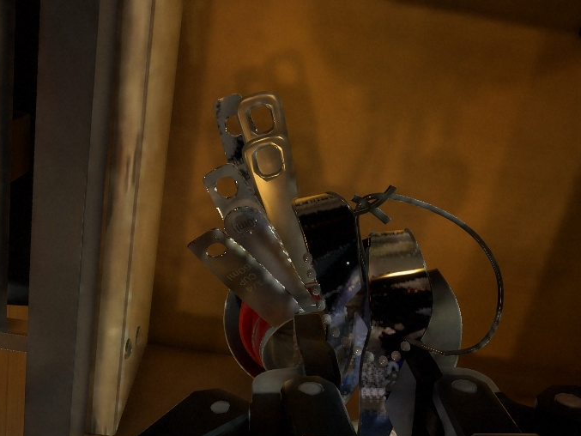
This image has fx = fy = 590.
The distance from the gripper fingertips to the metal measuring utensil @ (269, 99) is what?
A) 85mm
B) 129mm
B
